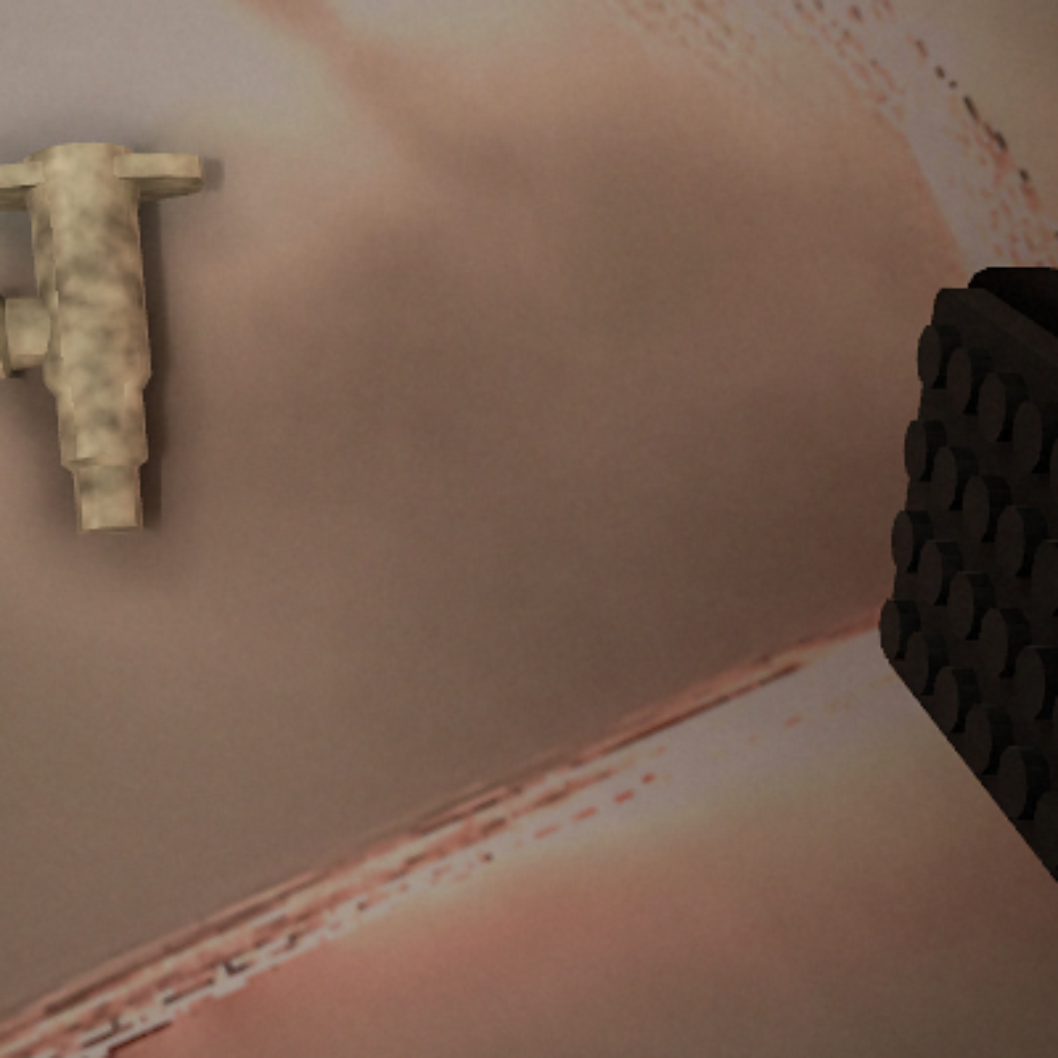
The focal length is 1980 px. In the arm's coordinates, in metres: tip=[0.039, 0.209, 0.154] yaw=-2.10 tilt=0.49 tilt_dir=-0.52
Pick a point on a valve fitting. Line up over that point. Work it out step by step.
Valve fitting: at (107, 300)
Going straight down, the gripper lands at: (199, 623)
Gap right in the picture ≈ -0.012 m
Gap up in the picture ≈ 0.040 m
Picture right, in the arm's axes = (cos(yaw), sin(yaw)) = (cos(-2.10), sin(-2.10)) = (-0.505, -0.863)
Picture up, in the arm's axes = (-sin(yaw), cos(yaw)) = (0.863, -0.505)
Move = gap right × picture right + gap up × picture up = -0.012 × (-0.505, -0.863) + 0.040 × (0.863, -0.505) = (0.041, -0.010) m
Target = tip + move = (0.039, 0.209) + (0.041, -0.010) = (0.080, 0.199) m
Length of the move = √(0.041² + (-0.010)²) = 0.042 m
Lined up already (within 0.02 m)? 0.042 ≥ 0.02, so no
